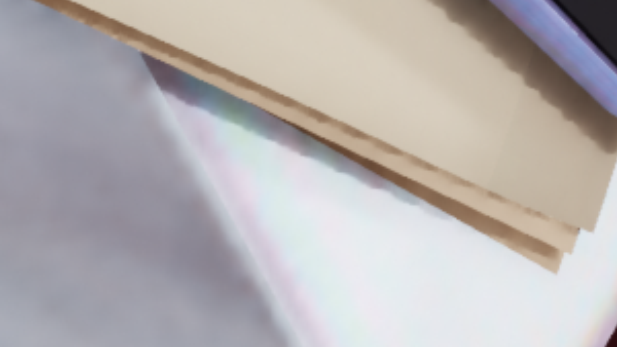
Question: Determine the distance from the spot at (418,337) to the spot at (334,42). Answer in cm.
Answer: It's about 7.9cm.

Question: distance from camera to the spot at (418,337) in cm?
Answer: Maybe 24.9cm.

Question: Can you tell how far the spot at (552,249) is from the camera in cm?
Answer: Close to 28.2cm.

